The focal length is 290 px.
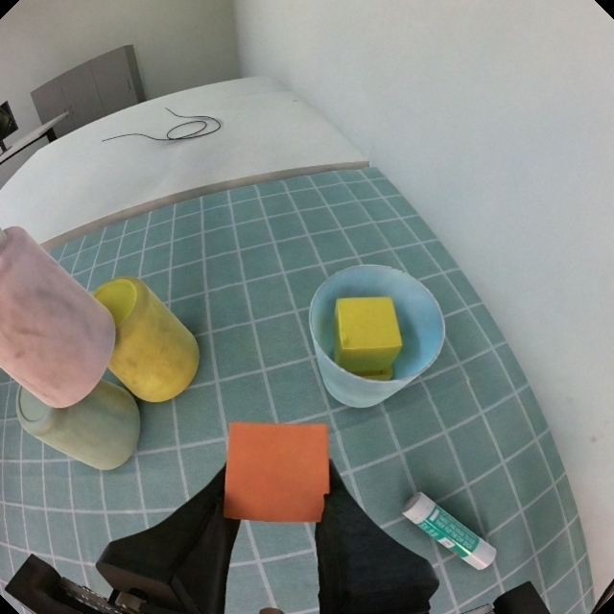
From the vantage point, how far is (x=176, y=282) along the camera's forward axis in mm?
278

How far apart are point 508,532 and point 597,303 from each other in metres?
0.180

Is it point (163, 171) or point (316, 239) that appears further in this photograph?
point (163, 171)

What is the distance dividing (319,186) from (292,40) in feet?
2.165

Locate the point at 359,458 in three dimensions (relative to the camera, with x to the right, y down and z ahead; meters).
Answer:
(0.037, 0.106, 0.182)

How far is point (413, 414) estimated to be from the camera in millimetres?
199

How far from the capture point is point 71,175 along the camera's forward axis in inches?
19.83

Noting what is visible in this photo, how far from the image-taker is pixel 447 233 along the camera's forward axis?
0.291 metres

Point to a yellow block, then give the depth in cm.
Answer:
[366,345], 15.3 cm

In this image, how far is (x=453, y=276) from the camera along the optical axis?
0.274m

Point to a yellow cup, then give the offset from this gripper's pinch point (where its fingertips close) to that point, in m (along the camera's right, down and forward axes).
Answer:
(164, 365), offset (-0.090, -0.029, 0.078)

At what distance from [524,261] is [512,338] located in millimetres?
74

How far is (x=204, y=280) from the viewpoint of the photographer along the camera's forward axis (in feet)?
0.912

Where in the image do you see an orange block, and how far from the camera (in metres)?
(295, 460), 0.087 metres

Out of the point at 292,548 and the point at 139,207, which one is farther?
the point at 139,207

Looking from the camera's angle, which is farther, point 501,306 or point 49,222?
point 49,222

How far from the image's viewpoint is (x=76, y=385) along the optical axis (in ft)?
0.377

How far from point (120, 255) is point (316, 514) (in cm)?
35.6

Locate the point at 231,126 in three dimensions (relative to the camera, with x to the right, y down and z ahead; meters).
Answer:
(-0.169, -0.406, 0.548)

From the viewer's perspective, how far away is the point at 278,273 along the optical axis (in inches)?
11.04
